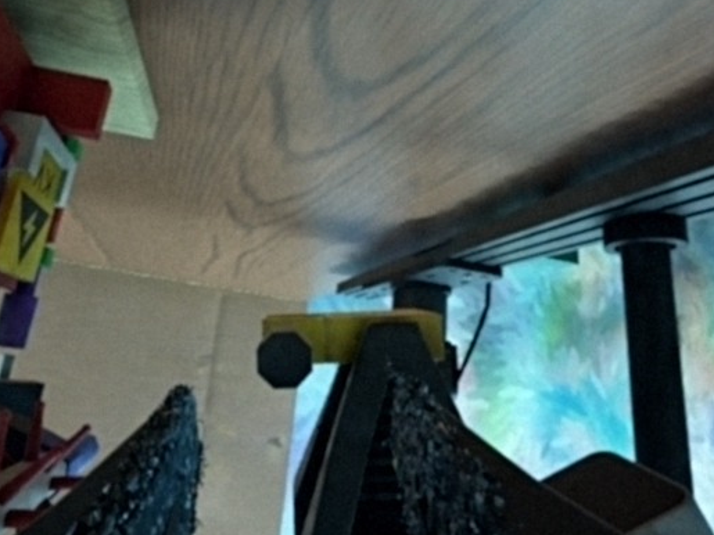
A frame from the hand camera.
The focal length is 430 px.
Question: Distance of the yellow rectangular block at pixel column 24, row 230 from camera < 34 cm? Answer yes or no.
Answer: yes

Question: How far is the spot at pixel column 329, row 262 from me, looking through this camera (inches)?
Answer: around 25.6 in

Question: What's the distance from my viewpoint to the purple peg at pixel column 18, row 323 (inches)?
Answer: around 7.1 in

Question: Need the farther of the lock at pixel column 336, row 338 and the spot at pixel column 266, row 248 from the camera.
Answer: the spot at pixel column 266, row 248

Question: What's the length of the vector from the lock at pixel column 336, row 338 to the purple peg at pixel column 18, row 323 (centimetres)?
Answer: around 16.4 cm

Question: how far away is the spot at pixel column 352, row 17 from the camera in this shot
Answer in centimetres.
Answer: around 18.6 cm

